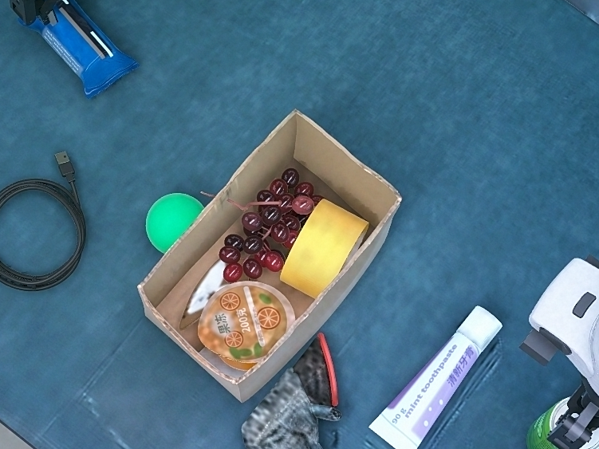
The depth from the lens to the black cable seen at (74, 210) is 1.6m.
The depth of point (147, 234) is 1.6m.
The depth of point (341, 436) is 1.6m.
